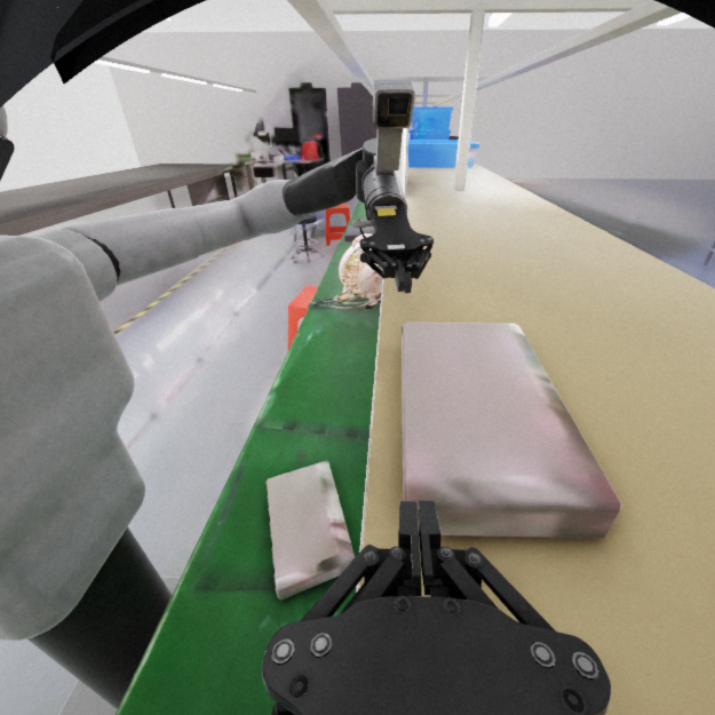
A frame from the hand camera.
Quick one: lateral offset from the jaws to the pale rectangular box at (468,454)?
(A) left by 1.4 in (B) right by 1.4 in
B
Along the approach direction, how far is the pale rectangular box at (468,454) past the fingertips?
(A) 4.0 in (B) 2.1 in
B
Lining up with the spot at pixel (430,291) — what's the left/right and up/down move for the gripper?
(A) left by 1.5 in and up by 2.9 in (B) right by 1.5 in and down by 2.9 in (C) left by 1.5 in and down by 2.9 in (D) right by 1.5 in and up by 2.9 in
D
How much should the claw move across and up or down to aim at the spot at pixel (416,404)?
right by 0.2 in and up by 0.4 in
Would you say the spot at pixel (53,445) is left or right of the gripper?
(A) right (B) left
B
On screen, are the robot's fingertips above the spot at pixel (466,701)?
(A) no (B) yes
B
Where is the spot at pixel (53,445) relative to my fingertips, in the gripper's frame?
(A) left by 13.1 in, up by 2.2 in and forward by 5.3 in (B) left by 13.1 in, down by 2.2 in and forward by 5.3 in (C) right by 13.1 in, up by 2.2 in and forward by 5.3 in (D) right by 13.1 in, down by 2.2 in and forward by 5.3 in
B
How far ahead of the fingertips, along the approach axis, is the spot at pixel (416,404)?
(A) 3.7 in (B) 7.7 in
A
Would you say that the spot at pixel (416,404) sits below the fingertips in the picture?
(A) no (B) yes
A
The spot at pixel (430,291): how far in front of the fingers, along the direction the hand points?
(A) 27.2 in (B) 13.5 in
B
